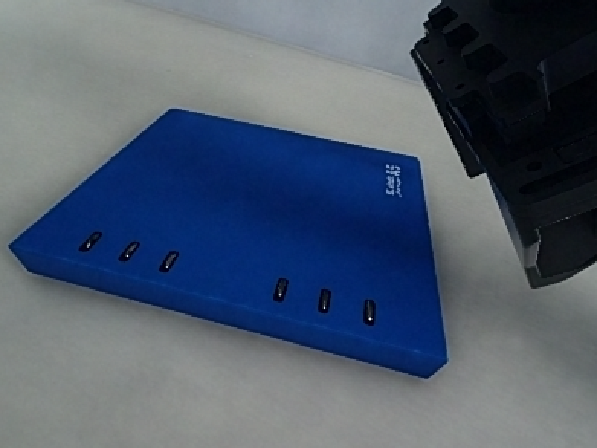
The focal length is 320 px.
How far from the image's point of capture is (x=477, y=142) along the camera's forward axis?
0.335ft

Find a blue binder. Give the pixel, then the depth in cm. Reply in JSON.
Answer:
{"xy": [358, 248], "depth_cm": 16.2}

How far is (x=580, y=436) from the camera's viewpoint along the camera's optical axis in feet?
0.44

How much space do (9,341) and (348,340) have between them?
5.55 inches

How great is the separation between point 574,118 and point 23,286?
21.7cm

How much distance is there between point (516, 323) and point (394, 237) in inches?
2.88

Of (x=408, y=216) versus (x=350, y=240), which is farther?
(x=408, y=216)

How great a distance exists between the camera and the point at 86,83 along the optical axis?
0.933 feet

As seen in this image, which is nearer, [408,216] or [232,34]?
[408,216]

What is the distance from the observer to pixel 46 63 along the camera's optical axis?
0.990ft

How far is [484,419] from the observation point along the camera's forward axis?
13.3cm

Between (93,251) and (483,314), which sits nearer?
(93,251)

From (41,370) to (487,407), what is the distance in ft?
0.60

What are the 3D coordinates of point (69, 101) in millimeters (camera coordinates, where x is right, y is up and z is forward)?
(-191, 99, 260)

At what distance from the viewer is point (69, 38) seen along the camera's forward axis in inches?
13.65

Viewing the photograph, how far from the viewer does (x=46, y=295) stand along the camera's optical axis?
143mm

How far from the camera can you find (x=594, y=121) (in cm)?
8.7

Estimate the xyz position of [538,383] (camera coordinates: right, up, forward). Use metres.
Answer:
(0.105, -0.071, 0.147)
